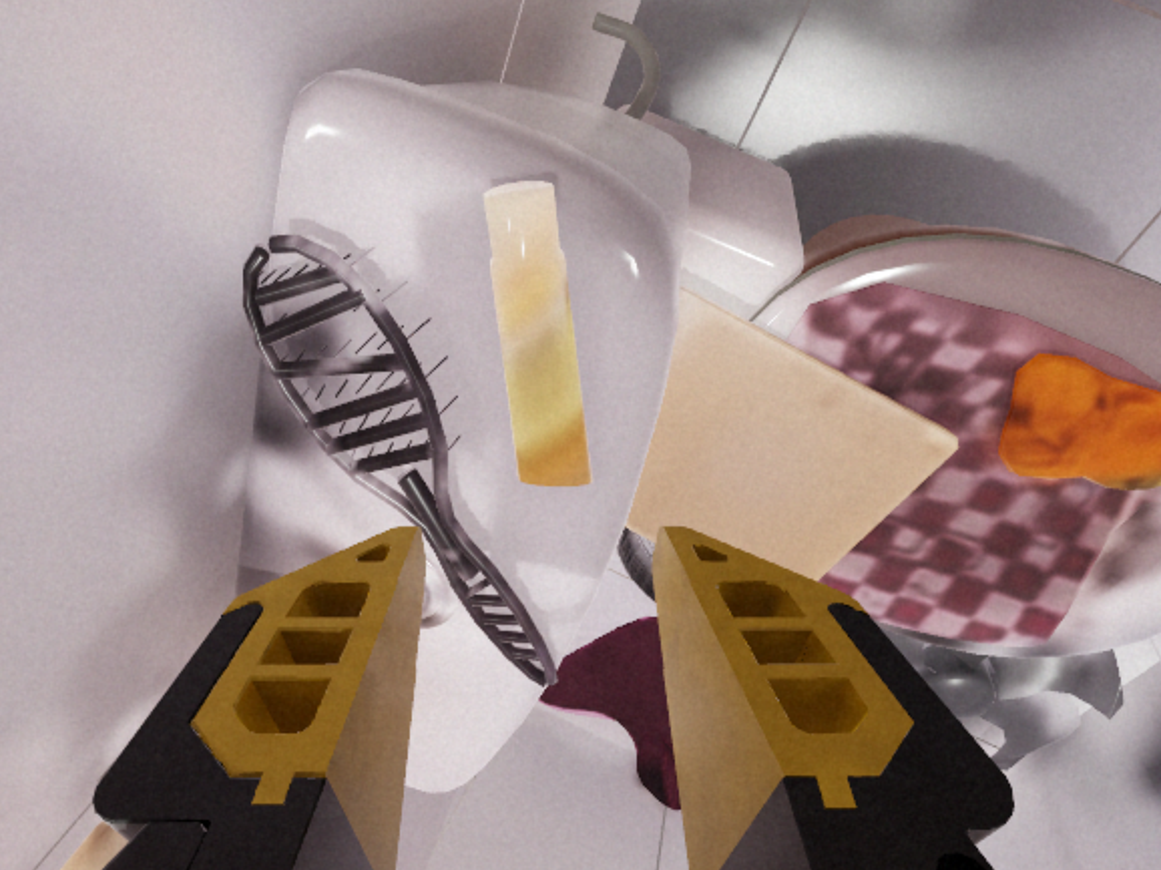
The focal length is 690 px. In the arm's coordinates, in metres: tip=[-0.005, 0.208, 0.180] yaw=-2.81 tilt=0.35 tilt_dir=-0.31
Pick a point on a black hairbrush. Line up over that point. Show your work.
Black hairbrush: pixel (436, 529)
Where the gripper would land: (626, 335)
Offset right in the picture: about -0.065 m
Offset up in the picture: about -0.081 m
Picture right, in the arm's axes = (cos(yaw), sin(yaw)) = (cos(-2.81), sin(-2.81)) = (-0.946, -0.326)
Picture up, in the arm's axes = (-sin(yaw), cos(yaw)) = (0.326, -0.946)
Move = offset right * picture right + offset up * picture up = -0.065 * (-0.946, -0.326) + (-0.081) * (0.326, -0.946) = (0.035, 0.098) m
Target = tip + move = (-0.005, 0.208) + (0.035, 0.098) = (0.030, 0.306) m
Length of the move = sqrt(0.035^2 + 0.098^2) = 0.104 m
Already lined up (within 0.02 m)? 0.104 >= 0.02, so no
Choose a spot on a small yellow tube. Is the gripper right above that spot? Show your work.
Small yellow tube: pixel (537, 272)
Where the gripper would land: (626, 335)
Offset right in the picture: about -0.025 m
Offset up in the picture: about 0.026 m
Picture right, in the arm's axes = (cos(yaw), sin(yaw)) = (cos(-2.81), sin(-2.81)) = (-0.946, -0.326)
Picture up, in the arm's axes = (-sin(yaw), cos(yaw)) = (0.326, -0.946)
Move = offset right * picture right + offset up * picture up = -0.025 * (-0.946, -0.326) + 0.026 * (0.326, -0.946) = (0.032, -0.016) m
Target = tip + move = (-0.005, 0.208) + (0.032, -0.016) = (0.027, 0.192) m
Length of the move = sqrt(0.032^2 + (-0.016)^2) = 0.036 m
Lined up (within 0.02 m)? 0.036 >= 0.02, so no
